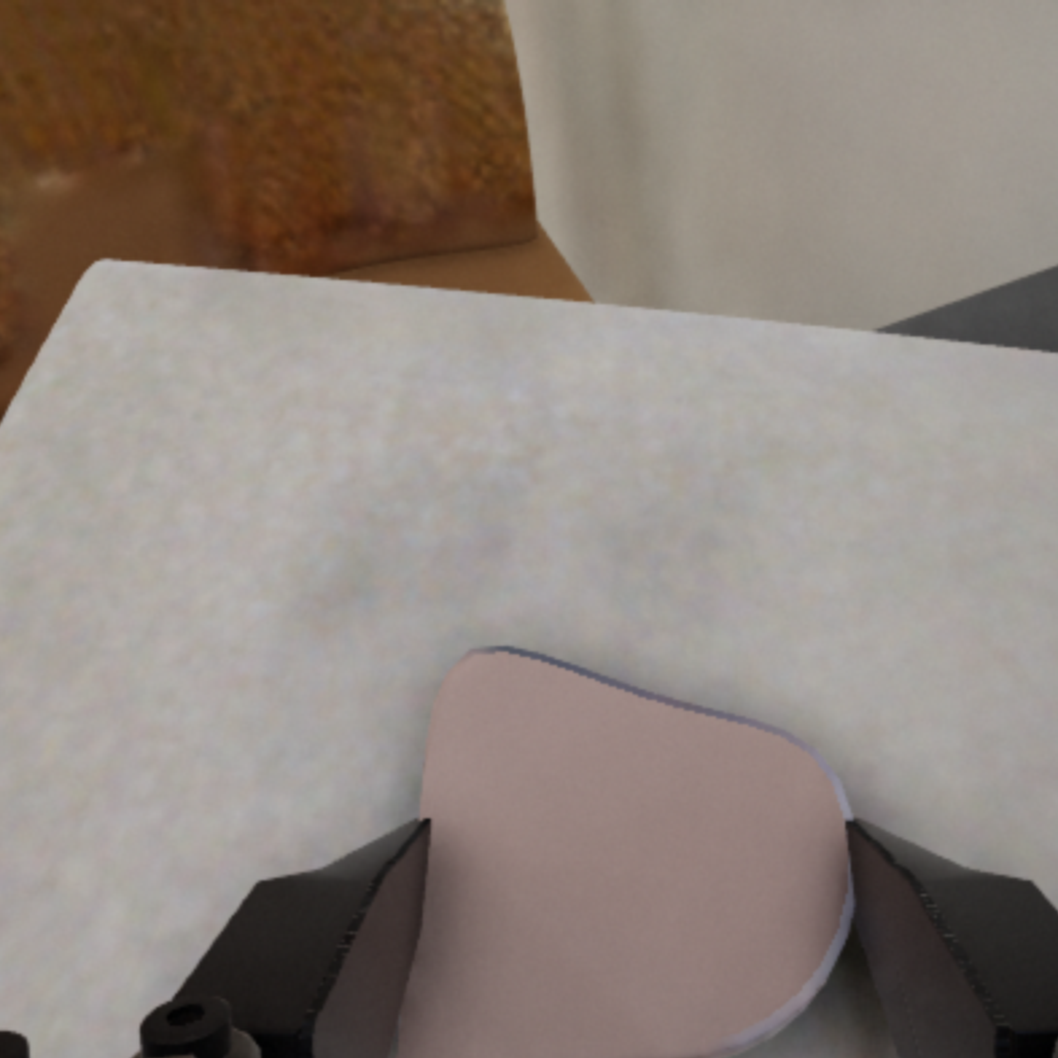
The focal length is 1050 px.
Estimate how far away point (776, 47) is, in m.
0.581
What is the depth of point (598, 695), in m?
0.148
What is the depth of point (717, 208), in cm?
71.5
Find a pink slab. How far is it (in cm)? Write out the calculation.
Pixel: (674, 825)
Edge pixels: (428, 858), (853, 898)
Apparent span = √((853 - 428)² + (898 - 858)²) = 427 px
True span ≈ 5.4 cm
Distance from the camera = focal length × true span / apparent span = 1050 × 5.4 / 427 = 13.3 cm
